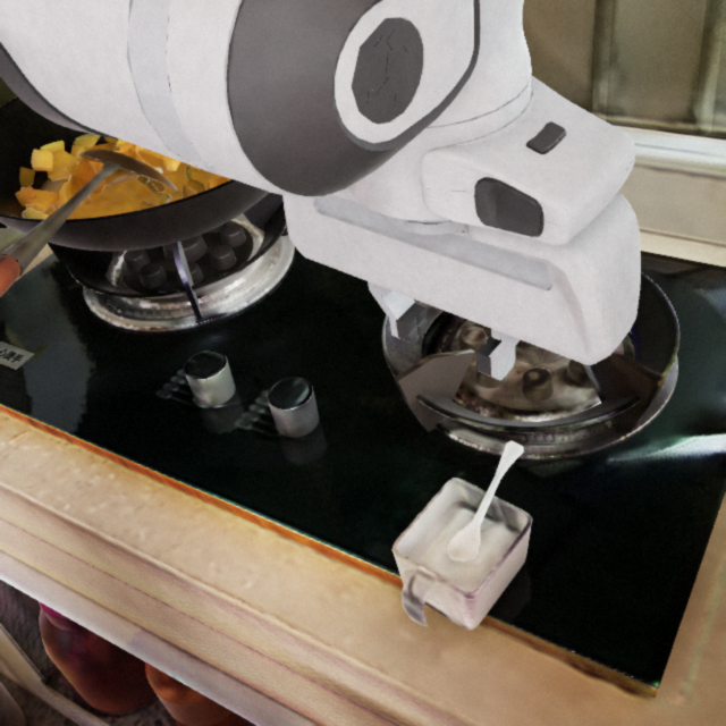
* **the stove knob seen at column 219, row 383 width across:** 3.7 cm
* **depth reading for the spatula:** 74.5 cm
* **the stove knob seen at column 219, row 383 vs the seasoning box closest:** The seasoning box
* **the white plastic spoon compared to the black wok seen at column 176, row 227, nearer:** The white plastic spoon
